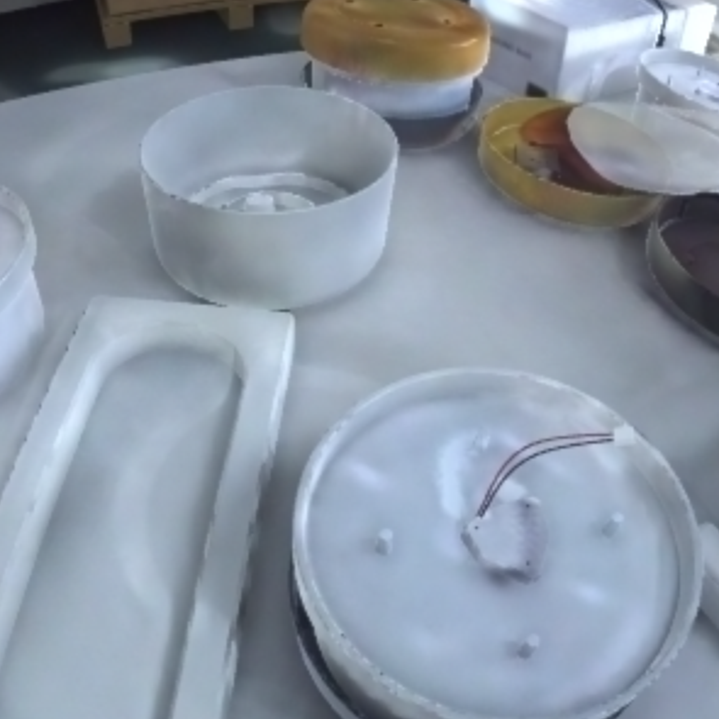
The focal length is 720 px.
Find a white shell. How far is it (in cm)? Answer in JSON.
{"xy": [235, 157], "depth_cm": 55.2}
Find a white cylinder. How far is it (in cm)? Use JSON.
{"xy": [469, 622], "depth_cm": 25.5}
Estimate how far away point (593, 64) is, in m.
0.694
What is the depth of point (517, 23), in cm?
67.6
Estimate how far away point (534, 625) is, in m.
0.255
